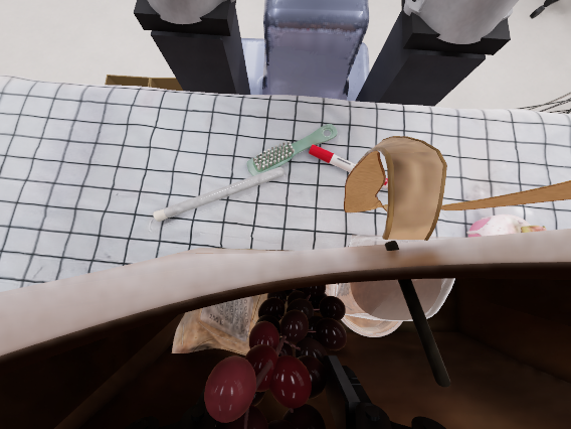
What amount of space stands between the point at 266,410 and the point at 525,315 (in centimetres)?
26.0

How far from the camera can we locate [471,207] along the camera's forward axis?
126 millimetres

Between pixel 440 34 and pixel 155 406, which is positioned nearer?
pixel 155 406

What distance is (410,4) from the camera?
359 millimetres

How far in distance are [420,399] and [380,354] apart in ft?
0.211

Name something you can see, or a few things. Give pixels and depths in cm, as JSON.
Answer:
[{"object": "clear tube", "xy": [177, 208], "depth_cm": 27.9}, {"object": "green utensil", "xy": [316, 138], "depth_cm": 32.4}]

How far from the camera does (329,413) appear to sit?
13.9cm

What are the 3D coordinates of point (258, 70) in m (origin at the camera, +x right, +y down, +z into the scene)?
(-0.111, -0.556, 0.752)

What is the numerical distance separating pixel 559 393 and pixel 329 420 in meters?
0.199

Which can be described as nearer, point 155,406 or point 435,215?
point 435,215

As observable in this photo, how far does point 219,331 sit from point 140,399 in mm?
76

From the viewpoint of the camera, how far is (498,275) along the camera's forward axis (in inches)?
0.49

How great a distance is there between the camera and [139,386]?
155 mm

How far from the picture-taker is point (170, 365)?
0.618 ft

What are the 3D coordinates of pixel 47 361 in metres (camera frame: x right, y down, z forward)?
(-0.100, 0.062, 0.073)

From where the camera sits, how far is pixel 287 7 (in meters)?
0.359

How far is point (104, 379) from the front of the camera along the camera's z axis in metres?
0.088

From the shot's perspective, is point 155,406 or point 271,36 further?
point 271,36
